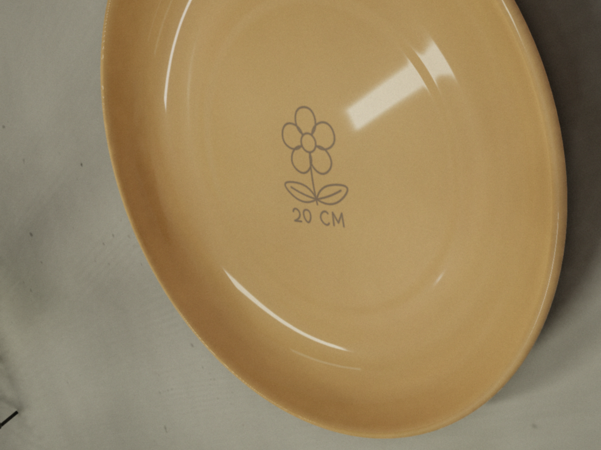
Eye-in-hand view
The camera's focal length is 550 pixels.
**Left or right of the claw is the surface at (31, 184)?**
Left.

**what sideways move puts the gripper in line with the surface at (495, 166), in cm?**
Right 4.1 cm.

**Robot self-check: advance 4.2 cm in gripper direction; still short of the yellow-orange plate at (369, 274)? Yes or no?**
Yes.

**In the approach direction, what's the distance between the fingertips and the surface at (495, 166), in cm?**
8.0 cm.

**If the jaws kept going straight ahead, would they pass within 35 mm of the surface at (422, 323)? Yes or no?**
No.

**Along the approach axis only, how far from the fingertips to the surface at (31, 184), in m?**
0.282 m.

